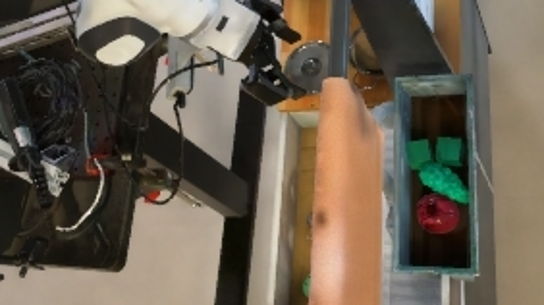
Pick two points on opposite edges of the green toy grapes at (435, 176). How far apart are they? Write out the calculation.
True span ≈ 7.6 cm
Edges: (416, 167), (468, 193)
Apparent span = √((468 - 416)² + (193 - 167)²) = 58 px
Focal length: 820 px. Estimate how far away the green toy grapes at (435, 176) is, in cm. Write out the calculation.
Depth = focal length · true span / apparent span = 820 · 7.6 / 58 = 107.4 cm
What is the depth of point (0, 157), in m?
1.362
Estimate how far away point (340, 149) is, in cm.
75.6
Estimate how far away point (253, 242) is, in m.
1.903
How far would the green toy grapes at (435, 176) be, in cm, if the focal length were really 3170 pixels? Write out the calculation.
Depth = focal length · true span / apparent span = 3170 · 7.6 / 58 = 415.4 cm
